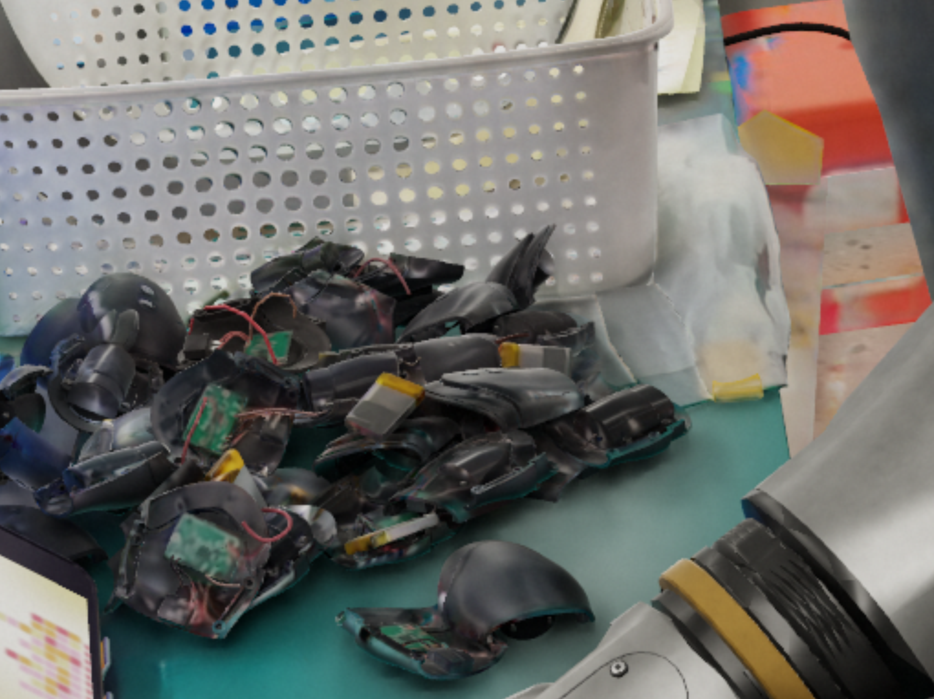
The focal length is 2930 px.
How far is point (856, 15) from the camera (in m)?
0.921
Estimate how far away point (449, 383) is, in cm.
117.3
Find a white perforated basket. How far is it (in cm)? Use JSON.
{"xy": [597, 156], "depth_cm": 131.5}
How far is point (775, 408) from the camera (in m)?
1.229
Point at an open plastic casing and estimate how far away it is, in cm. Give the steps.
Pixel: (165, 566)
Edge pixels: (135, 521), (260, 586)
Span in the image = sqrt((260 - 135)^2 + (586 - 521)^2) = 141 px
Real span: about 5.4 cm
Depth = focal length * real span / span in the image = 2930 * 5.4 / 141 = 112.2 cm
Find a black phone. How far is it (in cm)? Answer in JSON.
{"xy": [11, 652], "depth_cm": 101.3}
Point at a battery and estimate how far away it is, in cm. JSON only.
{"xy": [389, 416], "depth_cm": 115.5}
